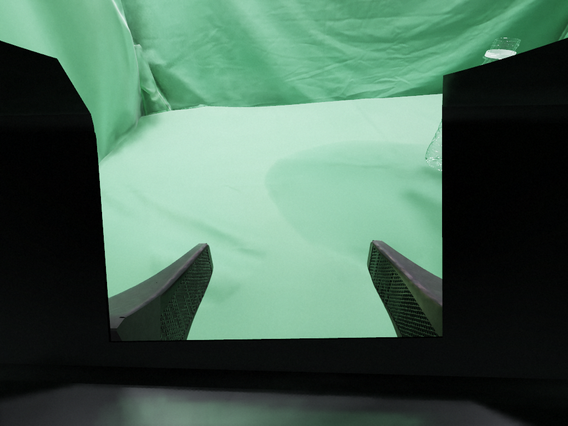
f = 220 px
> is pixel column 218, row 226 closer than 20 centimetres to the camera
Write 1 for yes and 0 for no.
0
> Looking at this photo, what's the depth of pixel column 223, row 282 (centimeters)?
25.6 centimetres.
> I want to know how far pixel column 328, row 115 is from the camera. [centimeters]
57.0 centimetres.
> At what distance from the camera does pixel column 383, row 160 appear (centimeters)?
41.4 centimetres.
